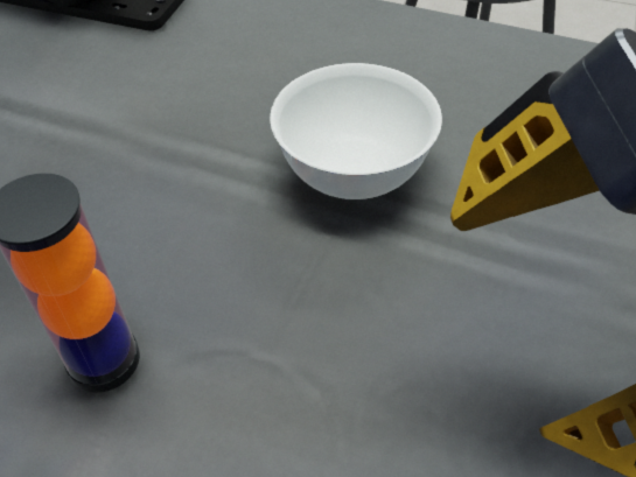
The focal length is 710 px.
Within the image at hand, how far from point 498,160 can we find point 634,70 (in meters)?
0.11

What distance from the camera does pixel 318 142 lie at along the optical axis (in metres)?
0.52

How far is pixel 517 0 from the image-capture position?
1189mm

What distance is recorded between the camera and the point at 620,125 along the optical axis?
172mm

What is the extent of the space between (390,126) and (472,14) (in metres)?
0.83

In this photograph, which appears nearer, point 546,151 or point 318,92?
point 546,151

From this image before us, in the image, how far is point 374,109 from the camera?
0.52 m

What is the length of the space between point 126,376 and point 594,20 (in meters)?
1.83

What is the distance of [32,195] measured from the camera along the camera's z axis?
12.41 inches

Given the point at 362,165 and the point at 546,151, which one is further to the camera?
the point at 362,165

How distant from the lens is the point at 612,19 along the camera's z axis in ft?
6.22

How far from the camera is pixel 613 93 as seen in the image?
0.569 feet

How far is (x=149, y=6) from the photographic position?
638mm

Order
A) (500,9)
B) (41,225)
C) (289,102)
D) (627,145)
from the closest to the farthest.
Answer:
(627,145), (41,225), (289,102), (500,9)

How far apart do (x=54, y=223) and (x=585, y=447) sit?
0.22 meters

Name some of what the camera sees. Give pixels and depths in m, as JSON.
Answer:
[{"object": "black round tube cap", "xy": [35, 207], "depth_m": 0.311}, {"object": "clear plastic tube", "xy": [110, 348], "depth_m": 0.377}, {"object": "white bowl", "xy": [339, 110], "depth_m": 0.521}]

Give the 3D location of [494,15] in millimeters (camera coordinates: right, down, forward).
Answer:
(473, -599, 1916)

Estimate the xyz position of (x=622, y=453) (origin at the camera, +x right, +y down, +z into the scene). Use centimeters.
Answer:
(9.4, 6.6, 22.4)
